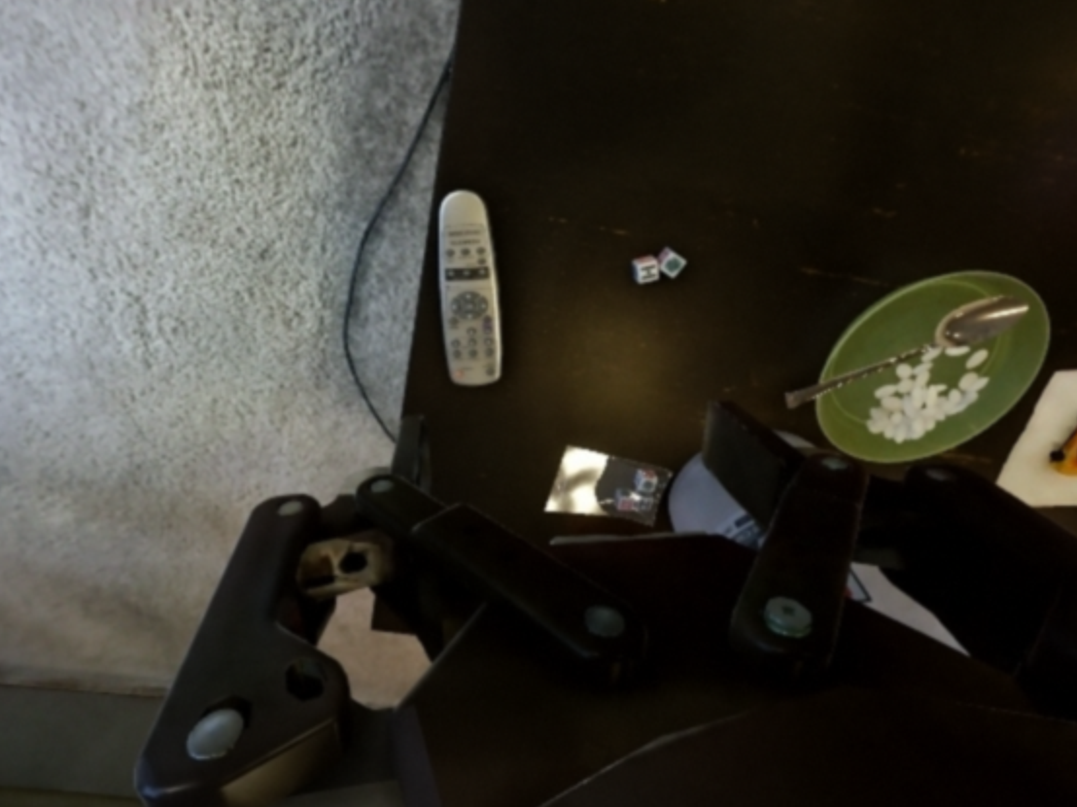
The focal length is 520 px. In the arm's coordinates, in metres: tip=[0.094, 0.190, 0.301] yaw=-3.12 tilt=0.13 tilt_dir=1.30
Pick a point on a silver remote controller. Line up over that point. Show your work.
Silver remote controller: pixel (477, 306)
Going straight down, the gripper lands at: (508, 234)
Gap right in the picture ≈ -0.026 m
Gap up in the picture ≈ -0.052 m
Picture right, in the arm's axes = (cos(yaw), sin(yaw)) = (cos(-3.12), sin(-3.12)) = (-1.000, -0.022)
Picture up, in the arm's axes = (-sin(yaw), cos(yaw)) = (0.022, -1.000)
Move = gap right * picture right + gap up * picture up = -0.026 * (-1.000, -0.022) + (-0.052) * (0.022, -1.000) = (0.025, 0.053) m
Goal = tip + move = (0.094, 0.190) + (0.025, 0.053) = (0.119, 0.243) m
Distance to move = sqrt(0.025^2 + 0.053^2) = 0.059 m
Lined up already (within 0.02 m)? 0.059 >= 0.02, so no
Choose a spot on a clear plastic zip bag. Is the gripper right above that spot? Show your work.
Clear plastic zip bag: pixel (630, 494)
Going straight down, the gripper lands at: (508, 234)
Gap right in the picture ≈ 0.123 m
Gap up in the picture ≈ -0.258 m
Picture right, in the arm's axes = (cos(yaw), sin(yaw)) = (cos(-3.12), sin(-3.12)) = (-1.000, -0.022)
Picture up, in the arm's axes = (-sin(yaw), cos(yaw)) = (0.022, -1.000)
Move = gap right * picture right + gap up * picture up = 0.123 * (-1.000, -0.022) + (-0.258) * (0.022, -1.000) = (-0.129, 0.255) m
Goal = tip + move = (0.094, 0.190) + (-0.129, 0.255) = (-0.035, 0.445) m
Distance to move = sqrt((-0.129)^2 + 0.255^2) = 0.286 m
Lined up (within 0.02 m)? 0.286 >= 0.02, so no
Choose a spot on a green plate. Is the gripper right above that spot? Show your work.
Green plate: pixel (869, 335)
Going straight down, the gripper lands at: (508, 234)
Gap right in the picture ≈ 0.319 m
Gap up in the picture ≈ -0.096 m
Picture right, in the arm's axes = (cos(yaw), sin(yaw)) = (cos(-3.12), sin(-3.12)) = (-1.000, -0.022)
Picture up, in the arm's axes = (-sin(yaw), cos(yaw)) = (0.022, -1.000)
Move = gap right * picture right + gap up * picture up = 0.319 * (-1.000, -0.022) + (-0.096) * (0.022, -1.000) = (-0.321, 0.089) m
Goal = tip + move = (0.094, 0.190) + (-0.321, 0.089) = (-0.227, 0.279) m
Distance to move = sqrt((-0.321)^2 + 0.089^2) = 0.333 m
Lined up (within 0.02 m)? 0.333 >= 0.02, so no
